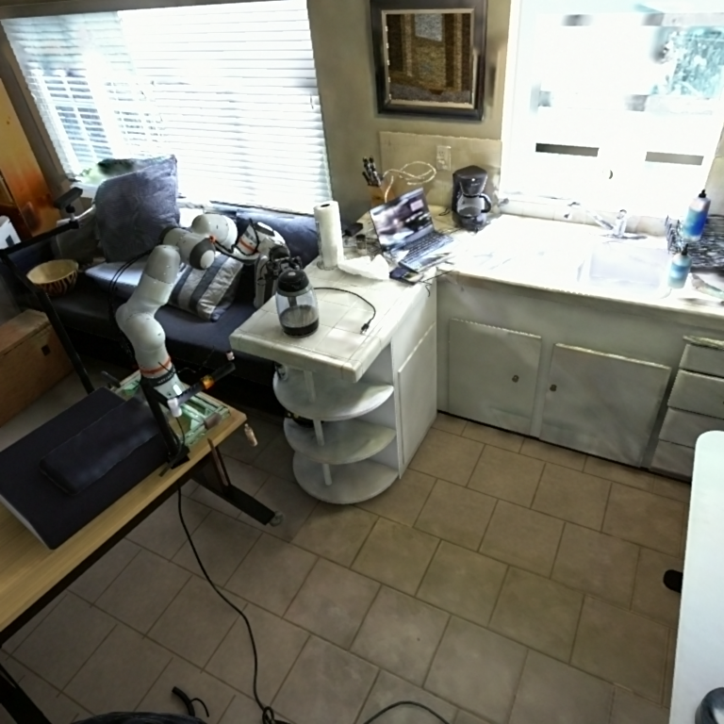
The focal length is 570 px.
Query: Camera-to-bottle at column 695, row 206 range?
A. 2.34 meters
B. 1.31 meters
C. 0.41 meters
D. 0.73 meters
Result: A
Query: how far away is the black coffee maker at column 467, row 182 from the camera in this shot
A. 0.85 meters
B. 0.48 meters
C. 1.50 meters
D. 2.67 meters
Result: D
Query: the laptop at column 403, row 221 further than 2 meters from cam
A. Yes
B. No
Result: A
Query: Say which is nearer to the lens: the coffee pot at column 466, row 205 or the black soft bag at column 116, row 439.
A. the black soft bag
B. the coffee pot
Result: A
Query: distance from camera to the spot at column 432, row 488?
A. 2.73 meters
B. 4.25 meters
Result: A
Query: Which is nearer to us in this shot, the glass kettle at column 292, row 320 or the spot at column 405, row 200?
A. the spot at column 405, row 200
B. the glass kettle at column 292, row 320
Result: B
